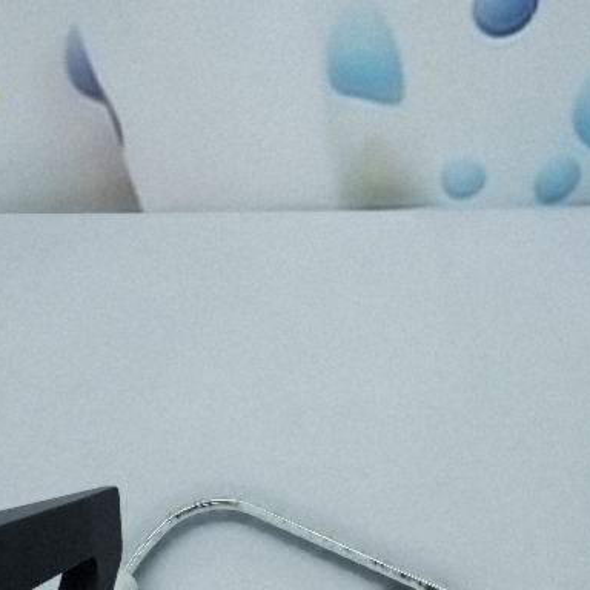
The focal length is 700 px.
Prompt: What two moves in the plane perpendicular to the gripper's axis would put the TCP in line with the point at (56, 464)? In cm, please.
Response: 10.6 cm left, 5.2 cm down

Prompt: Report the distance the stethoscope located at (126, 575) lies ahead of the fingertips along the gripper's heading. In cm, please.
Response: 7.5 cm

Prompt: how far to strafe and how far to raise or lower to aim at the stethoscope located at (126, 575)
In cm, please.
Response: 6.7 cm left, 6.4 cm down

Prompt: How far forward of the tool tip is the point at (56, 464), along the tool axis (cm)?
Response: 12.8 cm

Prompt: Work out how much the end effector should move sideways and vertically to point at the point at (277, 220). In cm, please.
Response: 3.0 cm left, 2.3 cm up

